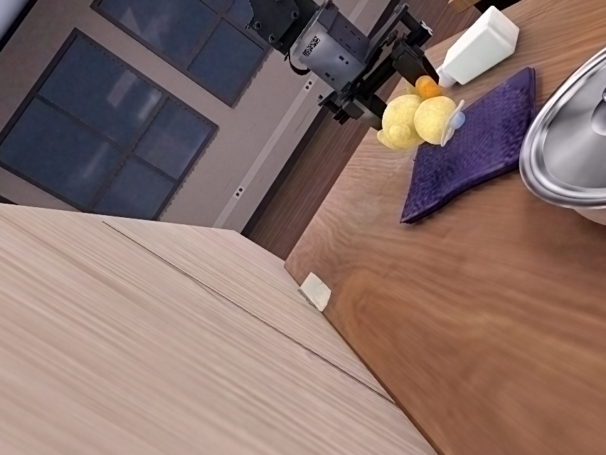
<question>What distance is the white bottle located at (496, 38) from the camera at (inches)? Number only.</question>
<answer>12.3</answer>
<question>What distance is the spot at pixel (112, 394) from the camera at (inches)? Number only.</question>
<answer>3.4</answer>
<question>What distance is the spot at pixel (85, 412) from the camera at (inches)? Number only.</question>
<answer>3.1</answer>
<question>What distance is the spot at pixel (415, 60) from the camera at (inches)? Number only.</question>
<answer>10.7</answer>
